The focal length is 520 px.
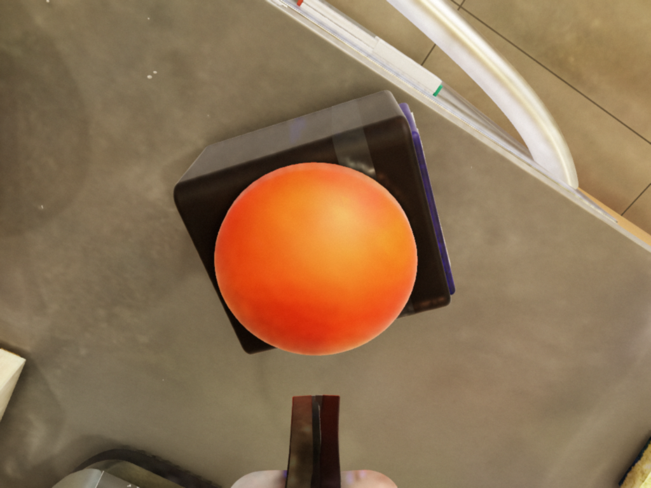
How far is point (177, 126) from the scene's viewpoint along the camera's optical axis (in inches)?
11.23

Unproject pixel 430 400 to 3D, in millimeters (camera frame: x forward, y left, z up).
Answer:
(369, -75, -112)

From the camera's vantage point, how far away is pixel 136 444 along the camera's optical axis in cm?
39.1

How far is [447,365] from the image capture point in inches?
13.98

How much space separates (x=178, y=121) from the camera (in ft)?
0.932

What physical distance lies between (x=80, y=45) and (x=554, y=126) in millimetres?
302

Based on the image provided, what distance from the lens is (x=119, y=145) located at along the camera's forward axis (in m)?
0.291

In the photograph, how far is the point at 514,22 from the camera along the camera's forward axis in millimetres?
1045

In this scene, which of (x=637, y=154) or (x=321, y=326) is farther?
(x=637, y=154)

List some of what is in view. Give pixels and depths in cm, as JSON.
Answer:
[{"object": "magnet sign", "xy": [407, 67], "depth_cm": 31.6}, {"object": "orange-topped black box", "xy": [294, 207], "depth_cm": 19.3}]

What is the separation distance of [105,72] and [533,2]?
3.286 ft

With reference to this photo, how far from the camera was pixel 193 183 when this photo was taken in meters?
0.223

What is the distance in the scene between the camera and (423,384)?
0.363 m

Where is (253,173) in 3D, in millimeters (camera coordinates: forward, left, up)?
(218, 30, 30)

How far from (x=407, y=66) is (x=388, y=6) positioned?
0.811 meters

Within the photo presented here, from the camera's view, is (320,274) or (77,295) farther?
(77,295)

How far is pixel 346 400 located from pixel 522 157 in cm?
20.5

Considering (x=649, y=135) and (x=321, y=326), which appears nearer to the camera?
(x=321, y=326)
